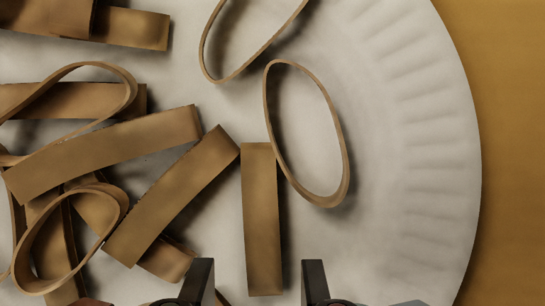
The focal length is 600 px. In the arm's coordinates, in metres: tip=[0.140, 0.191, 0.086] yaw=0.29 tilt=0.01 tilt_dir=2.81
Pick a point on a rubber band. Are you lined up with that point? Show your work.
Rubber band: pixel (45, 177)
Spot straight below the gripper: (259, 265)
Error right in the image ≈ -0.072 m
Error up in the image ≈ 0.034 m
Image right, in the arm's axes = (cos(yaw), sin(yaw)) = (cos(0.29), sin(0.29)) = (0.958, 0.286)
Image up, in the arm's axes = (-sin(yaw), cos(yaw)) = (-0.286, 0.958)
Move = error right × image right + error up × image up = -0.072 × (0.958, 0.286) + 0.034 × (-0.286, 0.958) = (-0.079, 0.012) m
New position = tip + move = (0.140, 0.191) + (-0.079, 0.012) = (0.061, 0.203) m
Distance to move = √((-0.079)² + 0.012²) = 0.080 m
Lined up (within 0.02 m)? 0.080 ≥ 0.02, so no
